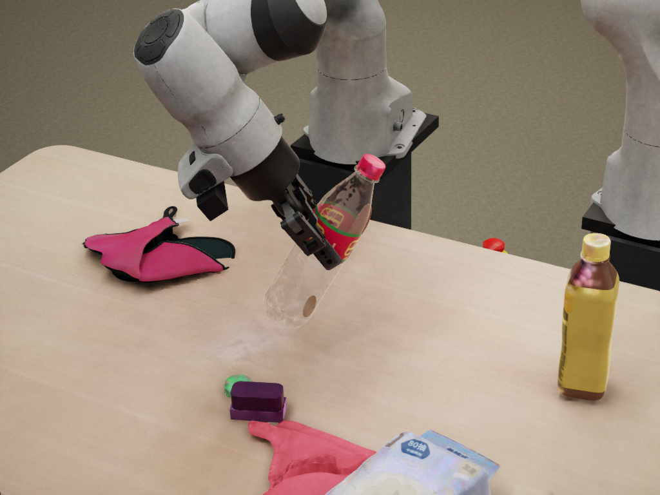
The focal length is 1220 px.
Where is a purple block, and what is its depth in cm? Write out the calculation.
Pixel: (267, 405)
Edges: (231, 400), (286, 403)
Size in the image = sqrt((286 - 231)^2 + (403 - 400)^2) = 55 px
Real size: about 6.7 cm
Distance from the camera = focal length * real size / size in the image = 1220 * 6.7 / 55 = 148.6 cm
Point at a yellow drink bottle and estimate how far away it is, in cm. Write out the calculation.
Pixel: (586, 279)
Edges: (562, 323), (612, 329)
Size in the image = sqrt((612 - 562)^2 + (329 - 323)^2) = 50 px
Real size: about 5.7 cm
Distance from the camera = focal length * real size / size in the image = 1220 * 5.7 / 50 = 139.1 cm
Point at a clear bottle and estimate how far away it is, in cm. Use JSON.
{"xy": [339, 210], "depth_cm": 140.4}
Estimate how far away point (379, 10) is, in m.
1.872
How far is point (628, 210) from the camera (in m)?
1.725
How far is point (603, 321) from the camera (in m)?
1.375
